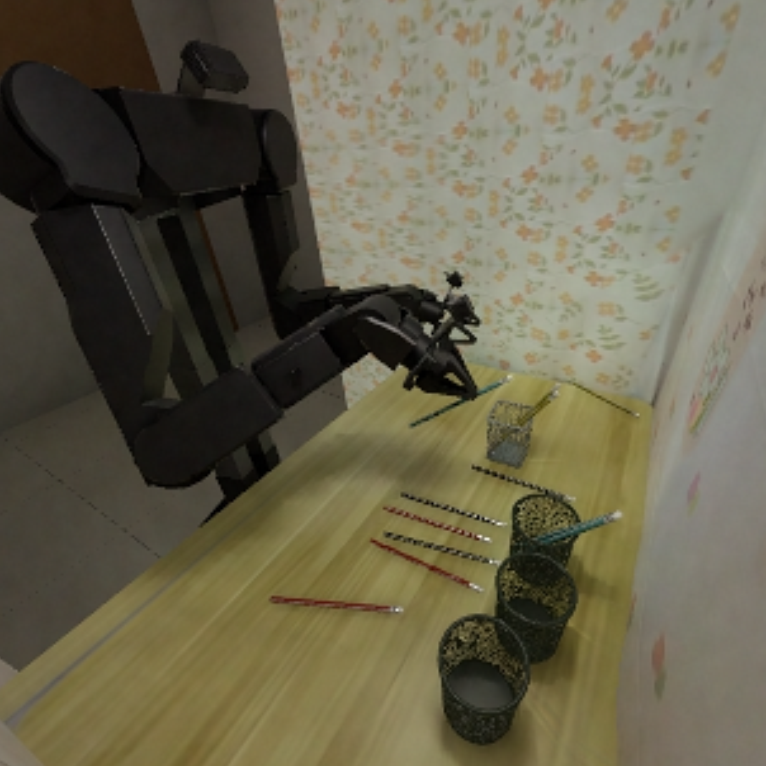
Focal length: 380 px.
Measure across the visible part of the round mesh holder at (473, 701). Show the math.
True size: about 8.2 cm
Edges: (441, 679), (530, 679)
Size in the image = 530 - 441 = 89 px
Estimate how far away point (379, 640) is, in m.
0.48
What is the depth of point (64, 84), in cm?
40.7
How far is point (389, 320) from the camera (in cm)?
50.7
